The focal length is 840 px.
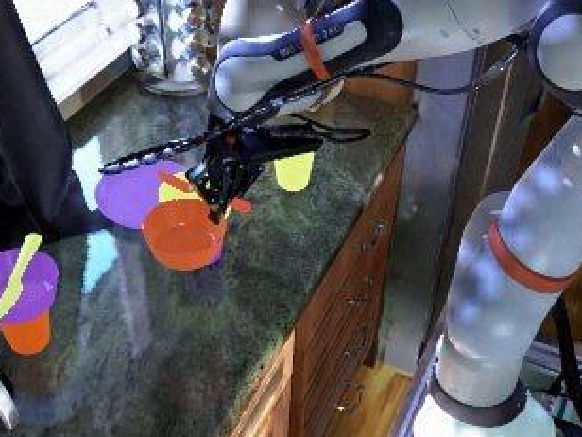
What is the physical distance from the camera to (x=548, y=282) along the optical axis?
90.3cm

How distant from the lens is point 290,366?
145.8 centimetres

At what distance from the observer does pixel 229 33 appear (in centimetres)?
107.6

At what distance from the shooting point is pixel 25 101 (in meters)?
1.376

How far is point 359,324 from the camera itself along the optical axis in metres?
2.004

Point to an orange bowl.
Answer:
(178, 248)

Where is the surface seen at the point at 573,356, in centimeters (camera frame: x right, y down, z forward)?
(39.2, 19.1, 113.5)

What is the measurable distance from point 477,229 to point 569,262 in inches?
5.50

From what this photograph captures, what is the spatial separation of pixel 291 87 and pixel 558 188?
311 mm

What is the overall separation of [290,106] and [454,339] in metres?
0.336

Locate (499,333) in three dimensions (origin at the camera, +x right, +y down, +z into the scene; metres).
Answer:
(0.230, 0.126, 0.905)

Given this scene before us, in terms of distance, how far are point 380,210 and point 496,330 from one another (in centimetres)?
92.0

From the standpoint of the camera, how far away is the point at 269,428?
57.21 inches

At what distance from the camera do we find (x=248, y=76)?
96.5cm

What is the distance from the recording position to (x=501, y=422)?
3.639 feet
